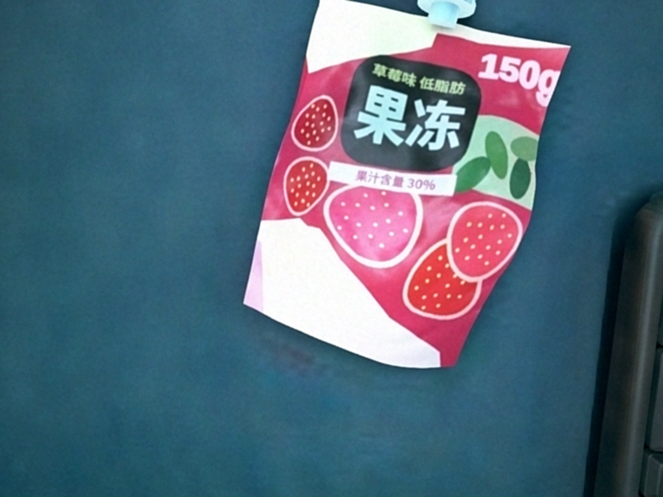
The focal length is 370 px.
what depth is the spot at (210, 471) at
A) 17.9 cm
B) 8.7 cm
A

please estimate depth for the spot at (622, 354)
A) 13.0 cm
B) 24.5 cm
A

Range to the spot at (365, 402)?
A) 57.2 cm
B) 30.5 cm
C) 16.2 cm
C

